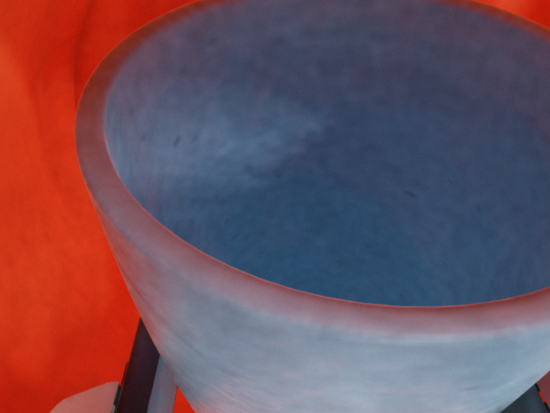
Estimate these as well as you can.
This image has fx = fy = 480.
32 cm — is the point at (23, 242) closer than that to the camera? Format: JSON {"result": true}
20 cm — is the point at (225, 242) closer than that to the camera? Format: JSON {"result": true}
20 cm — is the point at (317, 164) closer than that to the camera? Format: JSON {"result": true}
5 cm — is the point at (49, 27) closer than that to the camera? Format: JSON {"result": false}
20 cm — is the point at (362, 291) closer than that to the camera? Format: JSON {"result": true}
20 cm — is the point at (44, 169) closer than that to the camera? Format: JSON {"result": true}
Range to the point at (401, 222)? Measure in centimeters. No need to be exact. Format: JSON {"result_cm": 12}
